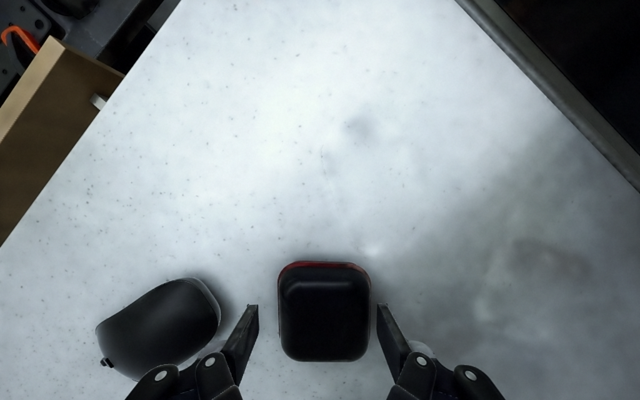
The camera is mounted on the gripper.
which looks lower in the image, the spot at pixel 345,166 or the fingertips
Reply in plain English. The fingertips are lower in the image.
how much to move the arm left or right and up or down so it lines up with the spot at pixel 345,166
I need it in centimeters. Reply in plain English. The gripper is lined up with the spot at pixel 345,166 once it moves 2.2 centimetres to the right and 10.9 centimetres up.
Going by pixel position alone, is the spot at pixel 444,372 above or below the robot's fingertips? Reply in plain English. In the picture, the spot at pixel 444,372 is below the robot's fingertips.
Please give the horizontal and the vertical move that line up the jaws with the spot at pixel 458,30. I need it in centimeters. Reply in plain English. Centering the claw on the spot at pixel 458,30 means moving it 10.4 centimetres to the right and 20.8 centimetres up.
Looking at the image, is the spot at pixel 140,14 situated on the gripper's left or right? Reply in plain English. Relative to the gripper, the spot at pixel 140,14 is on the left.
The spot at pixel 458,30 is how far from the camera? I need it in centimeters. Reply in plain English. Measured from the camera, the spot at pixel 458,30 is 13.8 centimetres away.
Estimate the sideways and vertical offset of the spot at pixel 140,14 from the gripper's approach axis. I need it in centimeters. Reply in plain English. To center the spot at pixel 140,14 on the tool axis, the gripper moves 23.5 centimetres to the left and 31.4 centimetres up.
